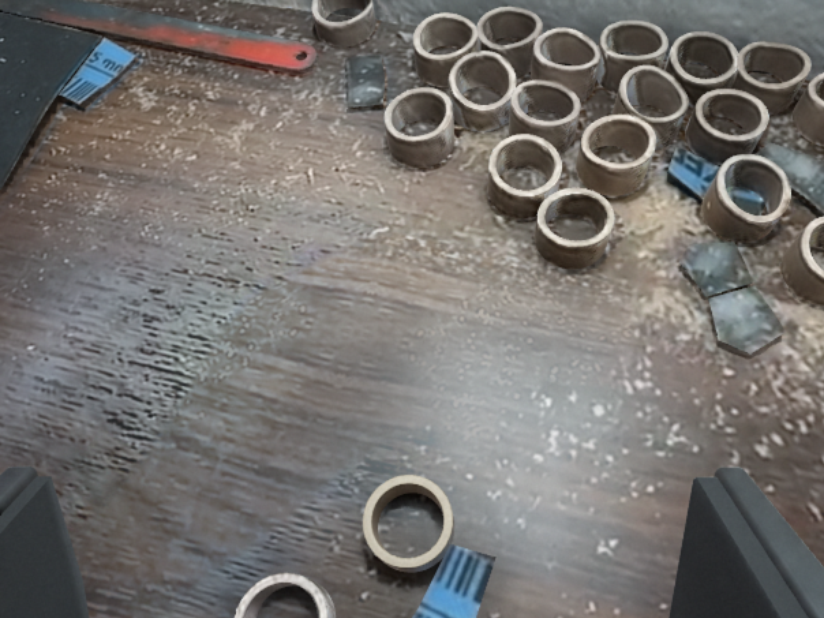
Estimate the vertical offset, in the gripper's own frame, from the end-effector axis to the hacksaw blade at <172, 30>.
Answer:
up by 7.3 centimeters
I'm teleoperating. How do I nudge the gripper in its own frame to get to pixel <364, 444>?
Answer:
left by 1.0 centimeters, down by 2.5 centimeters, forward by 6.9 centimeters
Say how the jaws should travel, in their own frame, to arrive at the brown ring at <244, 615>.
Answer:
left by 3.3 centimeters, down by 4.6 centimeters, forward by 3.4 centimeters
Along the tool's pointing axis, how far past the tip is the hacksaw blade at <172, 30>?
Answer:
17.6 centimeters
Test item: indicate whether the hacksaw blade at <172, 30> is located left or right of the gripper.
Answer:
left
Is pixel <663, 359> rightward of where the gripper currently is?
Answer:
yes
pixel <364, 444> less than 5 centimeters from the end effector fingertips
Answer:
no
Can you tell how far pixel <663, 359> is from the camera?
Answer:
17.7 centimeters
